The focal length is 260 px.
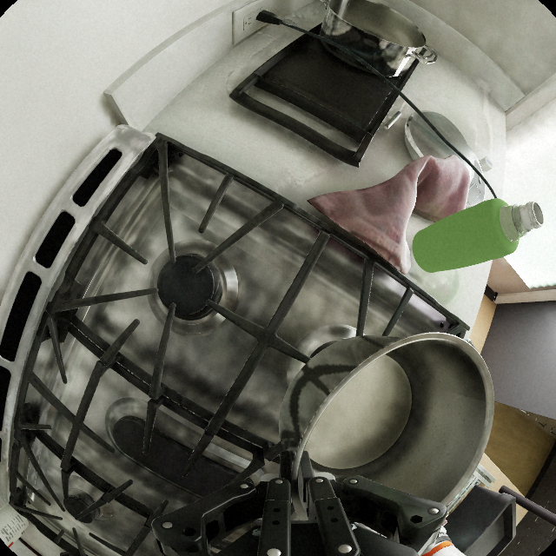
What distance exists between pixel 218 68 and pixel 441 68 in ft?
1.873

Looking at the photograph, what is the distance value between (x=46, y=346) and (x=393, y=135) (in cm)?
65.2

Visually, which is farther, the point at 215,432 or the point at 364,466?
the point at 215,432

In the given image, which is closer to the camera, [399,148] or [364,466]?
[364,466]

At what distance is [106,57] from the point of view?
0.188 m

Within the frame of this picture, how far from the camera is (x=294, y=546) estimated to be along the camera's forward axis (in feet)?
0.210

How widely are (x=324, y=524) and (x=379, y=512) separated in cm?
3.7

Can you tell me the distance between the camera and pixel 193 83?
34.7cm

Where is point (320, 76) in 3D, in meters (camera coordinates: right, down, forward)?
(0.073, -0.346, 0.356)

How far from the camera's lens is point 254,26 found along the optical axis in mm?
347

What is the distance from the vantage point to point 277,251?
35.8 cm

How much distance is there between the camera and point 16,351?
0.217 metres

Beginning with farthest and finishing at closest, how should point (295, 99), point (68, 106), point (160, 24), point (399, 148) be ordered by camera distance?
1. point (399, 148)
2. point (295, 99)
3. point (160, 24)
4. point (68, 106)

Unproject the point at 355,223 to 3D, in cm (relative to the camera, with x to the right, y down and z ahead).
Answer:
(8.8, -6.1, 28.4)

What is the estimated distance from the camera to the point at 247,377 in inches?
10.50

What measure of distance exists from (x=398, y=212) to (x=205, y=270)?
0.234 meters

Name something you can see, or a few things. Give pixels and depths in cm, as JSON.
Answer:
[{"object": "pink cloth", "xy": [445, 191], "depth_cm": 31.4}, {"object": "black griddle tray", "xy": [300, 75], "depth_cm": 35.2}, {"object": "steel pan", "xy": [384, 46], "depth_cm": 29.0}, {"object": "green bottle", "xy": [448, 246], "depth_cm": 26.7}]

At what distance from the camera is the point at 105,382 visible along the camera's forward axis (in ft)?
1.018
